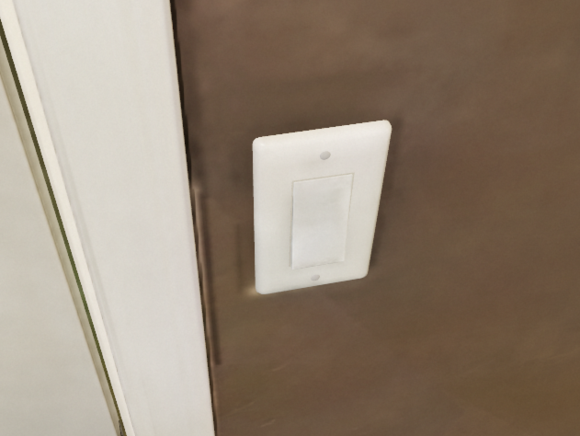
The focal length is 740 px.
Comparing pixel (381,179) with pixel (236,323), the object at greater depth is pixel (236,323).
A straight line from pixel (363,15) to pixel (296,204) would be 0.106 m long.
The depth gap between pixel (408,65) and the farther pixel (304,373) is 0.179 m.
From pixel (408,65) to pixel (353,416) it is 0.341 m.
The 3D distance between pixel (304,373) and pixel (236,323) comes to 0.092 m.
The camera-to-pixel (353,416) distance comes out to 0.600 m.
